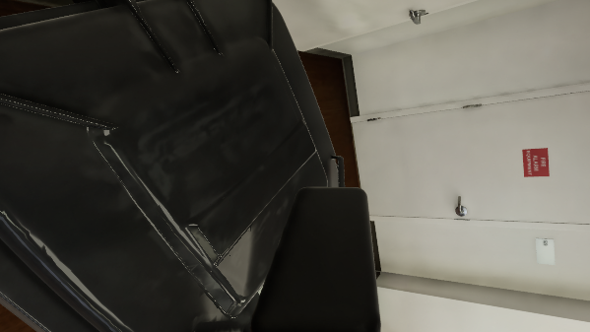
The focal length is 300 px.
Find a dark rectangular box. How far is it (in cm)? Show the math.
Position in the image: (308, 288)
Edge pixels: (261, 290), (377, 290)
Apparent span = 377 − 261 = 116 px
True span ≈ 4.7 cm
Depth = focal length × true span ÷ apparent span = 300 × 4.7 ÷ 116 = 12.2 cm
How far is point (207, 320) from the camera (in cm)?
34.0
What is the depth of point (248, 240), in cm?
37.4
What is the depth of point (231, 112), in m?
0.362
